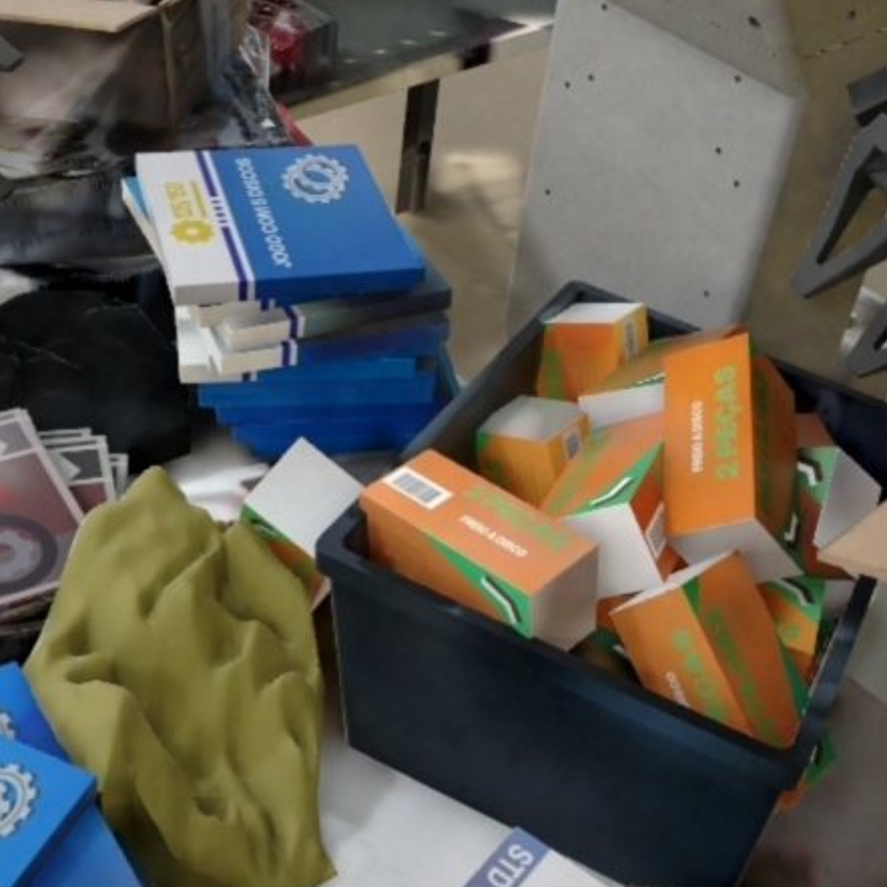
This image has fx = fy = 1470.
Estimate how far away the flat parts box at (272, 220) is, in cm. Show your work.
Actual span ≈ 12.6 cm
Endpoints: (152, 230), (390, 212)
Apparent span = √((390 - 152)² + (230 - 212)²) = 239 px
Depth = focal length · actual span / apparent span = 1470 · 12.6 / 239 = 77.5 cm
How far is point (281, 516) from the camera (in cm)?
67.6
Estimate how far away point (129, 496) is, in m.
0.663
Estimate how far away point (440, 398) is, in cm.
82.7
